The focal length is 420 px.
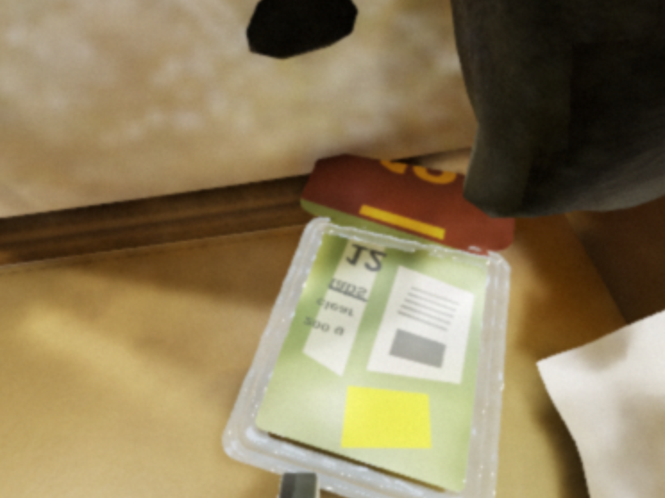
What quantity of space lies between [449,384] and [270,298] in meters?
0.085

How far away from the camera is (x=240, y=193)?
0.218 metres

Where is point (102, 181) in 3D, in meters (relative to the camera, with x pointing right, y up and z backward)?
(-0.101, 0.029, -0.180)

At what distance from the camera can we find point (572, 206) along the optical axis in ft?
0.239

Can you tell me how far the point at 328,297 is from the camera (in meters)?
0.165

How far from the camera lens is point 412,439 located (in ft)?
0.440

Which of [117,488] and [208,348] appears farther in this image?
[208,348]

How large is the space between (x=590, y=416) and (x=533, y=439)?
25mm

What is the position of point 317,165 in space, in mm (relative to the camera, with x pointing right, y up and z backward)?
(-8, 41, -207)

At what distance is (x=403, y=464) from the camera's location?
0.130 meters

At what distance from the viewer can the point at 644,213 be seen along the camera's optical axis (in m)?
0.199

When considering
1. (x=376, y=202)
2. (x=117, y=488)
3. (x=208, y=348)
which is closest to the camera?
(x=117, y=488)

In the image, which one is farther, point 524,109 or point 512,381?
point 512,381

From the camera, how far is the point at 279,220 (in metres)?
0.227

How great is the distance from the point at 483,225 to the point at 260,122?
104 mm

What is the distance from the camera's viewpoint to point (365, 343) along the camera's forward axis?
15.3cm

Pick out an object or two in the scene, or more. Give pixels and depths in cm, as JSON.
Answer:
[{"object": "green blister pack", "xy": [412, 395], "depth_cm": 14.2}]

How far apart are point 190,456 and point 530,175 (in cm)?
14.4
